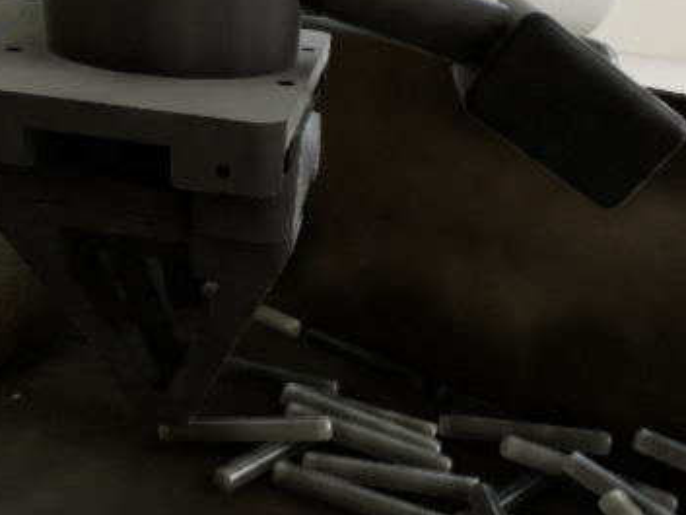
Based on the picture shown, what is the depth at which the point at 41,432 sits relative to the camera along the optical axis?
0.686 ft

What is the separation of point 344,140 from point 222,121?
151 millimetres

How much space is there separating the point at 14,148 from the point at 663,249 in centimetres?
17.5

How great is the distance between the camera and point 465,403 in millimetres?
249

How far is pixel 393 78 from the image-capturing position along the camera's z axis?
0.25m

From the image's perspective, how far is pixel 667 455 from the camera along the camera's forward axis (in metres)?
0.21

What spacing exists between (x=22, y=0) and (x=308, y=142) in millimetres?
104

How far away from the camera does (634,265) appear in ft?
0.71

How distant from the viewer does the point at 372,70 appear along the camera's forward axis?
0.26 m

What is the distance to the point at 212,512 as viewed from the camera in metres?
0.19

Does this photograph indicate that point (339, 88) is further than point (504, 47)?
Yes

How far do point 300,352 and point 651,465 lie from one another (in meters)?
0.13

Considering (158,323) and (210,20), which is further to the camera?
(158,323)

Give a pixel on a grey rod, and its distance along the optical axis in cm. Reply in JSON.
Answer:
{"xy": [296, 424], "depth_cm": 20.7}

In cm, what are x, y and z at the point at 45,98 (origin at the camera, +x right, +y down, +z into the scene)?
(-5.0, -2.7, 11.9)

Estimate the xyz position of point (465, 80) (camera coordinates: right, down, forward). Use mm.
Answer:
(25, -36, 154)

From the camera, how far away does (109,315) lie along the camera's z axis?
0.17 meters

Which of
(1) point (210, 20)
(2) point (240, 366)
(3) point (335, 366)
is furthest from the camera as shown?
(3) point (335, 366)
